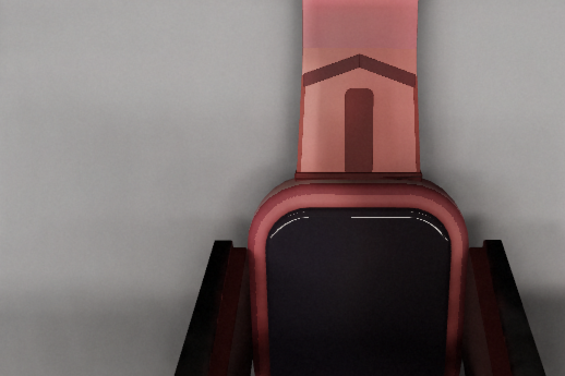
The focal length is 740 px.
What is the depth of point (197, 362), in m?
0.122
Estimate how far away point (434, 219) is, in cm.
14.2
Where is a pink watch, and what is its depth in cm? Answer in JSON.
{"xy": [380, 365], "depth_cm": 15.3}
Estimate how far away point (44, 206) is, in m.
0.158
